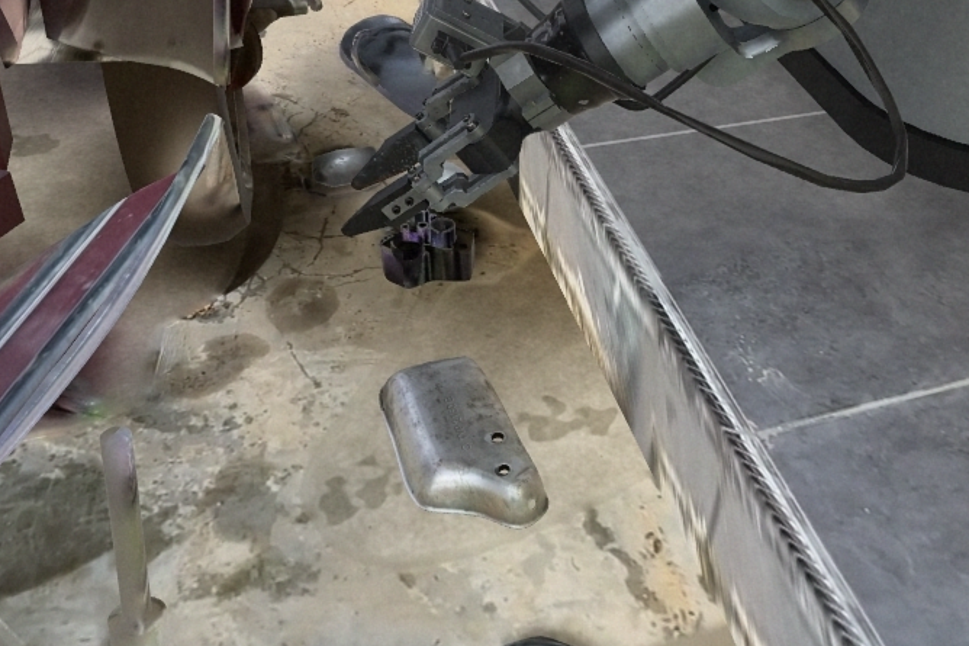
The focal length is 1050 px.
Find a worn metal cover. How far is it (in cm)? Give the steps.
Pixel: (451, 440)
Endpoints: (403, 479), (511, 425)
Size in pixels = sqrt((511 - 403)^2 + (479 - 425)^2) = 121 px
True size ≈ 10.6 cm
Distance = focal length * true size / size in pixels = 1050 * 10.6 / 121 = 92.0 cm
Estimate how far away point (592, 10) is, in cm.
57.1
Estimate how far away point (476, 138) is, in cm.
58.2
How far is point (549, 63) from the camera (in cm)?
57.9
